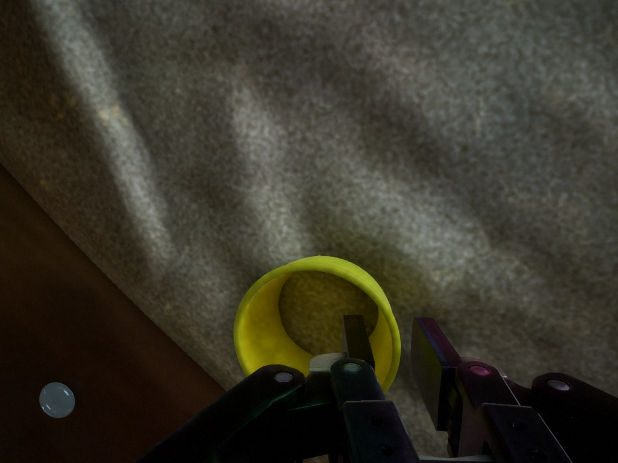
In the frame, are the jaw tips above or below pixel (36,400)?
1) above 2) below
1) above
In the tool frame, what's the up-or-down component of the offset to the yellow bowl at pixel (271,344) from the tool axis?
0.9 centimetres down
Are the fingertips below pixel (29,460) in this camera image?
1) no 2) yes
1) no
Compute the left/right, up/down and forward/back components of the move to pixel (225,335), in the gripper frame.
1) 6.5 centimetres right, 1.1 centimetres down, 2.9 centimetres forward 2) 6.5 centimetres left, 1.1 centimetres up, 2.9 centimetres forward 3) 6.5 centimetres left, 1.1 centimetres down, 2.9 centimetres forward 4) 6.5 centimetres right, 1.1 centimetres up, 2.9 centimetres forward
3) 6.5 centimetres left, 1.1 centimetres down, 2.9 centimetres forward
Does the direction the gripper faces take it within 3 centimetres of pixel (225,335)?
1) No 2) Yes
1) No
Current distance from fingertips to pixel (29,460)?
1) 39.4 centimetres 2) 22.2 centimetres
2) 22.2 centimetres
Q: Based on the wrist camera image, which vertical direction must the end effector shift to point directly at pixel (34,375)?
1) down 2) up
1) down
